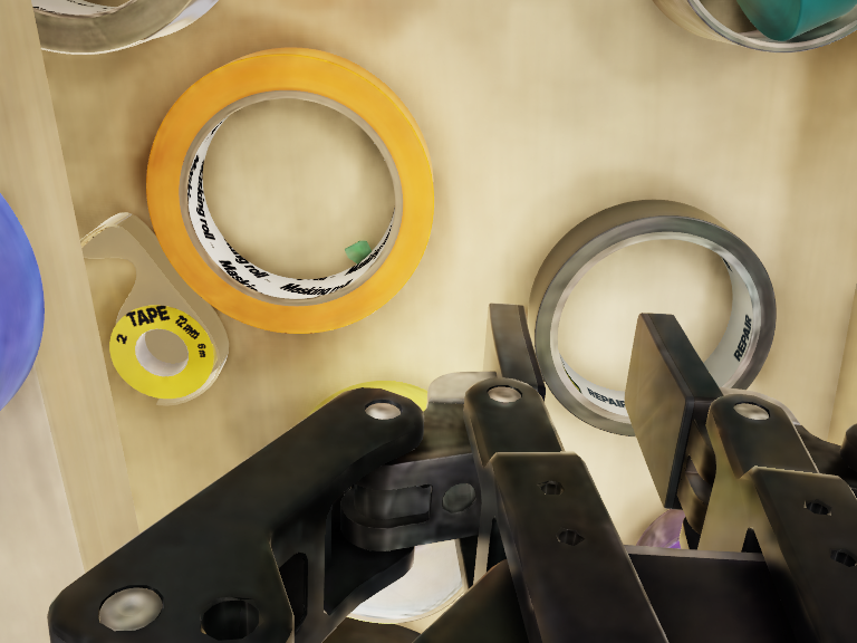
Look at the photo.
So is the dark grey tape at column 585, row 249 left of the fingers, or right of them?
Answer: right
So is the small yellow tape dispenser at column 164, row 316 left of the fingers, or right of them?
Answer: left
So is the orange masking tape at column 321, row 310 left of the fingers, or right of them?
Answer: left
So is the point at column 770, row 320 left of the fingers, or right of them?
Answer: right
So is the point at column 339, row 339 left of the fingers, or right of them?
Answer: left
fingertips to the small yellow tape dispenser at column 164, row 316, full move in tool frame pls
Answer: 140 mm left, 58 mm down, 152 mm forward
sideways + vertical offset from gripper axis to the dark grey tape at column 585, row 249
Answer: 26 mm right, 26 mm down
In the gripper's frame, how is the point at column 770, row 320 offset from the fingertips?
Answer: 100 mm right, 55 mm down, 146 mm forward
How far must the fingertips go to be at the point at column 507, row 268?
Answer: about 174 mm
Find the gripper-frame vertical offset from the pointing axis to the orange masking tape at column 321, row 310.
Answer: 51 mm down
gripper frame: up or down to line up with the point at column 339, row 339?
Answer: down
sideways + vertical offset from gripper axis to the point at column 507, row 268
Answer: 2 mm left, 43 mm down
